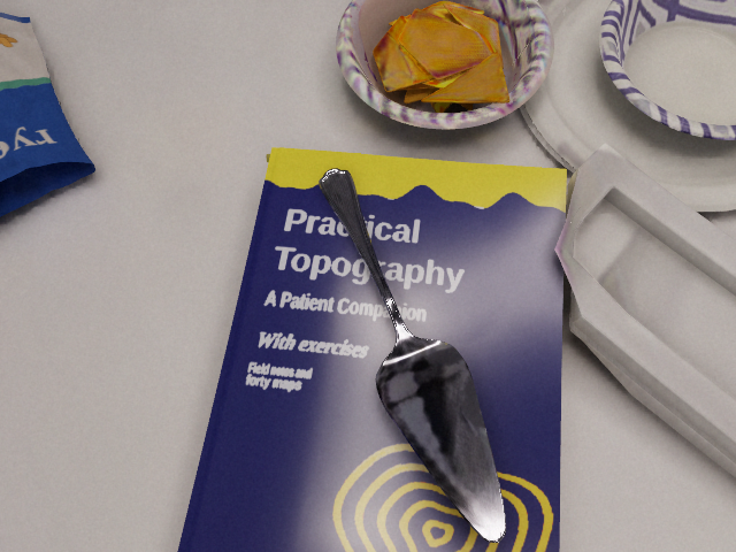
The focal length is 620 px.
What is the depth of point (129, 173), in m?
0.435
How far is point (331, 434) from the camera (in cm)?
32.0
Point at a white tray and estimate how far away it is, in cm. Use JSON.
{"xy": [668, 268], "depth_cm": 37.2}
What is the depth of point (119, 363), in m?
0.382
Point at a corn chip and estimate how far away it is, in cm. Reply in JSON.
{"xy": [401, 73], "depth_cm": 44.1}
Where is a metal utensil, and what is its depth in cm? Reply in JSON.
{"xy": [418, 400], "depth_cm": 31.6}
